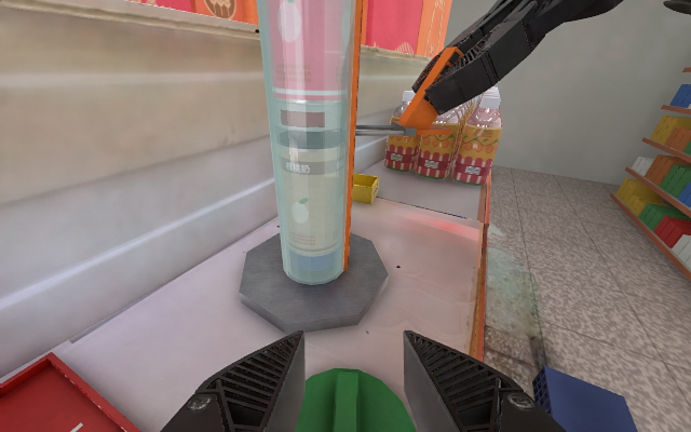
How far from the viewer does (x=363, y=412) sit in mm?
171

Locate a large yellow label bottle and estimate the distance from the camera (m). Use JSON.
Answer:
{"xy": [479, 139], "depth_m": 0.520}

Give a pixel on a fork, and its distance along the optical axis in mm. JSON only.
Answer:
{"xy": [414, 119], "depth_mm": 233}

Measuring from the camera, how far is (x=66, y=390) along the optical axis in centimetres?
18.6

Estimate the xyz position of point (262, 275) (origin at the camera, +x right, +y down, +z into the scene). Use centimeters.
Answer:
(-8.8, 6.4, 27.8)

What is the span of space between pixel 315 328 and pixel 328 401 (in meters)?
0.068

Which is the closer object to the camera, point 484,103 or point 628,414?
point 484,103

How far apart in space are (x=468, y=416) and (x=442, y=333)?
195 mm

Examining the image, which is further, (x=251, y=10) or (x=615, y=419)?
(x=615, y=419)

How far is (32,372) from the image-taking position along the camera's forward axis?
7.56 inches

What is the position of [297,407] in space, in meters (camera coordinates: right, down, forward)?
(-0.018, 0.072, 0.098)

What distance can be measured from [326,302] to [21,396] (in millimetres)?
222

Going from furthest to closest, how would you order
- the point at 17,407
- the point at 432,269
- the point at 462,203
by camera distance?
the point at 462,203 → the point at 432,269 → the point at 17,407

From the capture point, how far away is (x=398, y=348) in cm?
22.9

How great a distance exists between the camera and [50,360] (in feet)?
0.644

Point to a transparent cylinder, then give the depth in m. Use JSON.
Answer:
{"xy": [321, 248], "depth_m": 0.249}

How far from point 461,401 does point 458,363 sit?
0.020m

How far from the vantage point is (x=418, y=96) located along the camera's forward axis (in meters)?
0.232

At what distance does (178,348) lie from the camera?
221 mm

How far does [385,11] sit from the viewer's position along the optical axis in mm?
651
